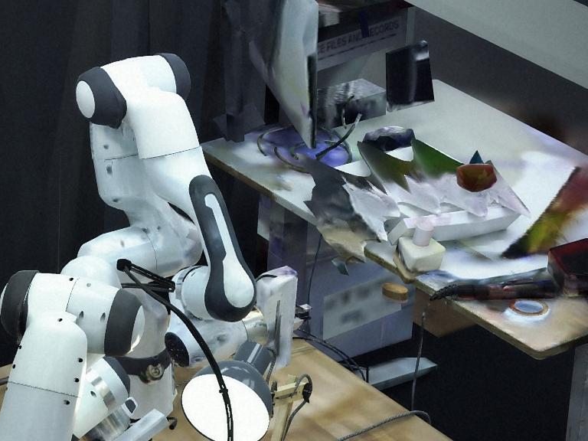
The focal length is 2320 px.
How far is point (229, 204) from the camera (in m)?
5.78
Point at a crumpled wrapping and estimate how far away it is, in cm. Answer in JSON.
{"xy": [358, 203], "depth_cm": 498.6}
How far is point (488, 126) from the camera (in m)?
5.56
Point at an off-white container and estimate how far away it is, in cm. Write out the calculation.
Location: (421, 259)
Endpoints: (395, 264), (436, 241)
Apparent size = √((436 − 395)² + (264 − 241)²) = 47 px
True size ≈ 9.9 cm
Distance = focal length × true size ÷ apparent size = 2320 × 9.9 ÷ 47 = 488.7 cm
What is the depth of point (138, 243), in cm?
426.5
